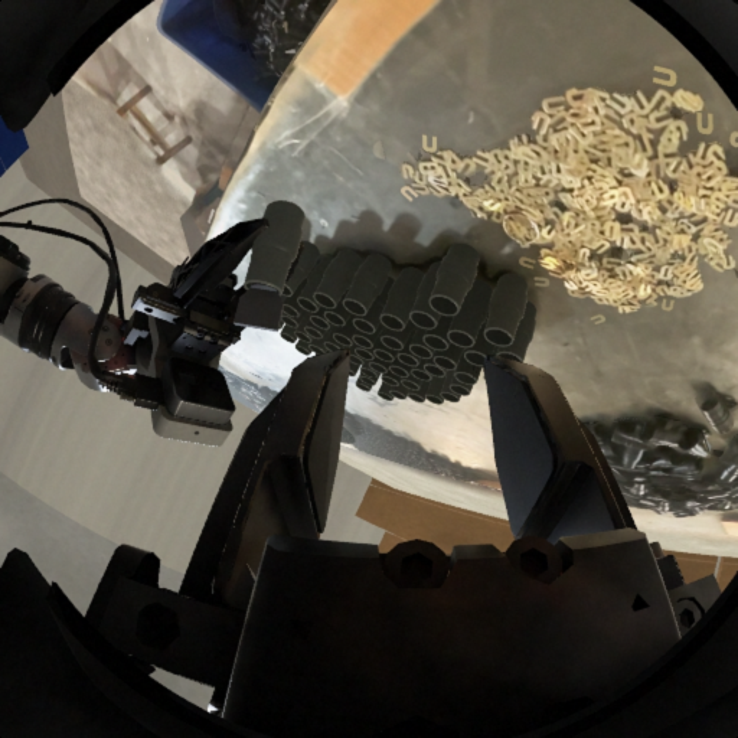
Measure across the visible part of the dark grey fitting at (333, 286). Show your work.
Physical span ≈ 5.3 cm
Edge pixels: (323, 306), (351, 251)
Apparent span = √((351 − 323)² + (306 − 251)²) = 62 px
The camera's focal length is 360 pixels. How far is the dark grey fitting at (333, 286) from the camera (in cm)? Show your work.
Depth = focal length × physical span / apparent span = 360 × 5.3 / 62 = 30.8 cm
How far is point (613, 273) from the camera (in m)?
0.179
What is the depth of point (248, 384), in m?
0.891
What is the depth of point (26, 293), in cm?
18.8
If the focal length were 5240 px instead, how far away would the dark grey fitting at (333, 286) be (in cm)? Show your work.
Depth = focal length × physical span / apparent span = 5240 × 5.3 / 62 = 447.9 cm
